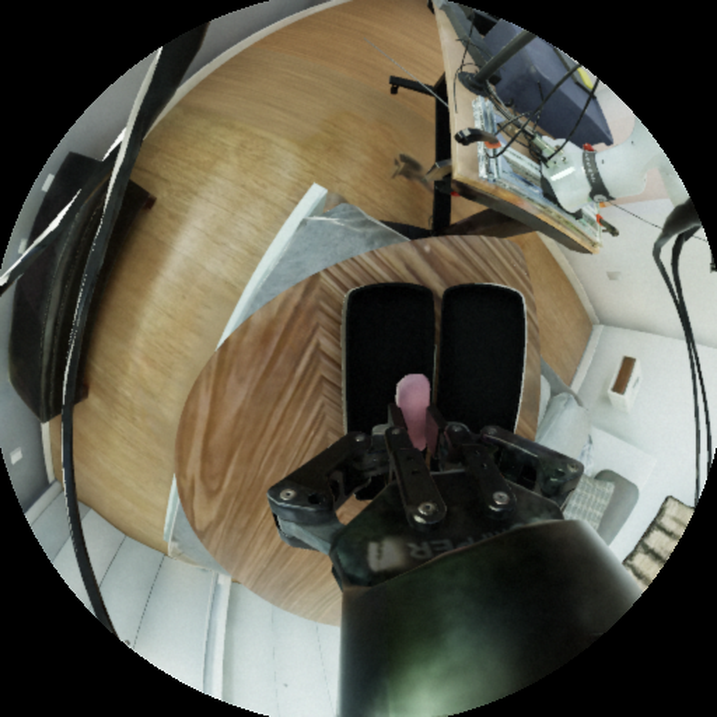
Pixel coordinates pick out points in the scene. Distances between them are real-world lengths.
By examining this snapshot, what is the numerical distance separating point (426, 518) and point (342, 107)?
64.91 inches

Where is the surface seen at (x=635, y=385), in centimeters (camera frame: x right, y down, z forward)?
(180.6, 17.8, 94.1)

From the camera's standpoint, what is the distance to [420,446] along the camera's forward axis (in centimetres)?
16.0

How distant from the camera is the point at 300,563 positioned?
0.220 m

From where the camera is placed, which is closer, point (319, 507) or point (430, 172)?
point (319, 507)

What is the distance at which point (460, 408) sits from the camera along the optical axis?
0.172 meters

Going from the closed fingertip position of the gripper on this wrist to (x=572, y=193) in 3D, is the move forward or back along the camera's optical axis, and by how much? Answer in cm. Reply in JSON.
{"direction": "forward", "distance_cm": 18.0}

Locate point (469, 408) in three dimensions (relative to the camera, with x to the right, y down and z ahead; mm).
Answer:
(79, 35, 165)

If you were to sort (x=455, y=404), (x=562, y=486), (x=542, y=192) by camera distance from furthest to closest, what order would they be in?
(x=542, y=192) → (x=455, y=404) → (x=562, y=486)

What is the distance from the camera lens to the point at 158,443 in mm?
1065

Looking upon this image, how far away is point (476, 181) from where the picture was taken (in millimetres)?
398

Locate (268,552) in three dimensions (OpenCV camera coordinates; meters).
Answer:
(-0.099, 0.212, 0.209)

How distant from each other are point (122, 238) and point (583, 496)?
261.8 cm

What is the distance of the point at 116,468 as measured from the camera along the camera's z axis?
1.016 metres

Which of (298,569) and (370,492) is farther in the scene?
(298,569)

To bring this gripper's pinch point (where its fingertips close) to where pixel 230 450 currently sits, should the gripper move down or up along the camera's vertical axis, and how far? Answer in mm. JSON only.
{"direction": "down", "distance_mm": 35}

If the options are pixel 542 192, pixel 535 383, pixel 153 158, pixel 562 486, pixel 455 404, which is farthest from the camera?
pixel 153 158

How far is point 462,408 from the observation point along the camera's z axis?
0.170m

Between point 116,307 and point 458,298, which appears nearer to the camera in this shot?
point 458,298

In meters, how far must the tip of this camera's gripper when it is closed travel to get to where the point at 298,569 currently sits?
0.242

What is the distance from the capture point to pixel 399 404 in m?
0.156

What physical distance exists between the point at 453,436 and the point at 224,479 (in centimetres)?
18.7

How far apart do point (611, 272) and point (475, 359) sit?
6.154 ft

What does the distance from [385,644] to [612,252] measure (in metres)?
1.880

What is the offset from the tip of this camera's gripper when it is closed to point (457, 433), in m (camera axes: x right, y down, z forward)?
(0.014, -0.001, -0.052)

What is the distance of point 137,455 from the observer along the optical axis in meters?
1.043

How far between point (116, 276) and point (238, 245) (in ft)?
2.405
